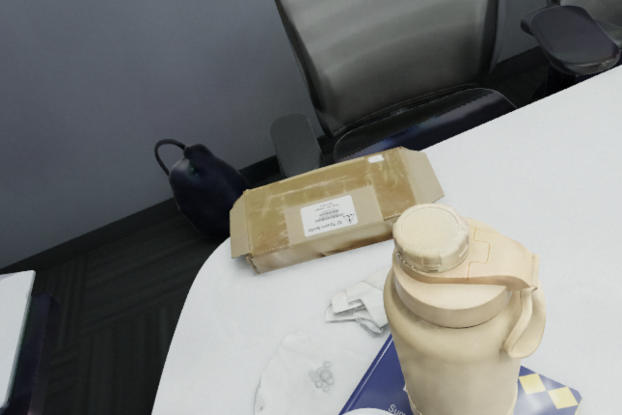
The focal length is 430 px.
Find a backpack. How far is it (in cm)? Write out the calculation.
Pixel: (201, 179)
Opposite edges: (177, 205), (222, 160)
Size in pixels = √((222 − 177)² + (205 − 160)²) = 64 px
Real size ≈ 23.6 cm
Distance from the camera = focal length × real size ÷ size in pixels = 430 × 23.6 ÷ 64 = 158.6 cm
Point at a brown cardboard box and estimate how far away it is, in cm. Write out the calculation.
Pixel: (342, 206)
Opposite edges: (230, 236), (438, 181)
Size in pixels = √((438 − 230)² + (236 − 181)²) = 215 px
Real size ≈ 31.3 cm
Distance from the camera = focal length × real size ÷ size in pixels = 430 × 31.3 ÷ 215 = 62.6 cm
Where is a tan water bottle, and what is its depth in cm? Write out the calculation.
Pixel: (481, 401)
Opposite edges: (397, 354), (519, 368)
Size in pixels = √((519 − 397)² + (368 − 354)²) = 123 px
Real size ≈ 8.1 cm
Distance from the camera = focal length × real size ÷ size in pixels = 430 × 8.1 ÷ 123 = 28.3 cm
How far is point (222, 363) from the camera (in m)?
0.58
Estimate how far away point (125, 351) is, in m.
1.58
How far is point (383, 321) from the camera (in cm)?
51.9
